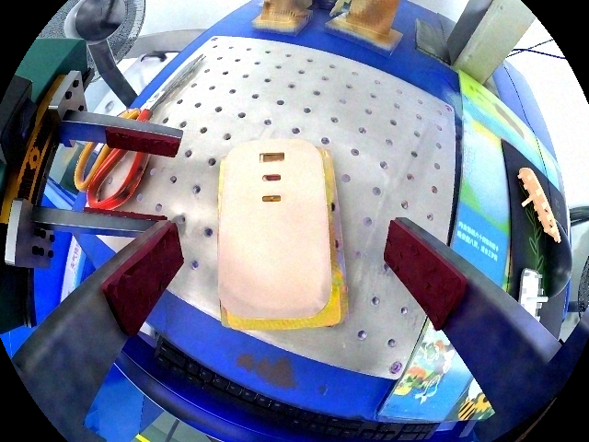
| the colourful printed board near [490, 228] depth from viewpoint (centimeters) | 14.0 |
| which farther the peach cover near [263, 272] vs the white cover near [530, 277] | white cover |
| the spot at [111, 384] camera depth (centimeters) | 24.3 |
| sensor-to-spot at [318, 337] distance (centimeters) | 12.3 |
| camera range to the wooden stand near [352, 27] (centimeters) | 19.9 |
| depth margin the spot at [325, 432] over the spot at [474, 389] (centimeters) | 7.3 |
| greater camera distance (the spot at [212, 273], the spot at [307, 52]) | spot at [307, 52] |
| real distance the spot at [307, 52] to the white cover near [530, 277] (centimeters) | 33.9 |
